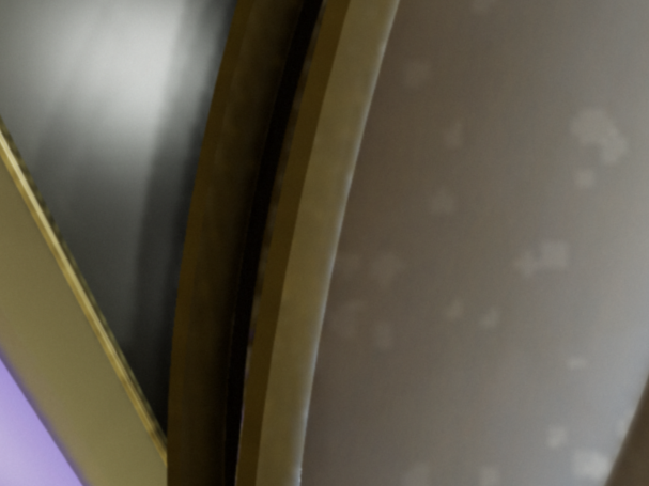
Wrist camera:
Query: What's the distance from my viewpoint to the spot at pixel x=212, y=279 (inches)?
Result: The spot at pixel x=212, y=279 sits 4.2 in from the camera.
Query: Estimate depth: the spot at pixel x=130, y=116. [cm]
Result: The depth of the spot at pixel x=130, y=116 is 12.1 cm.
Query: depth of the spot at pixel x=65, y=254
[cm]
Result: The camera sees the spot at pixel x=65, y=254 at a depth of 11.7 cm.
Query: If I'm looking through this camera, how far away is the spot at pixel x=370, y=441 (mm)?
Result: The depth of the spot at pixel x=370, y=441 is 152 mm.
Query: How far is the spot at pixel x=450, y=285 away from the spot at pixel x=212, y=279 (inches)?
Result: The straight-line distance between the spot at pixel x=450, y=285 and the spot at pixel x=212, y=279 is 2.9 in.
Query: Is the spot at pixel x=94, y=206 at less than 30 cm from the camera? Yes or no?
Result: Yes
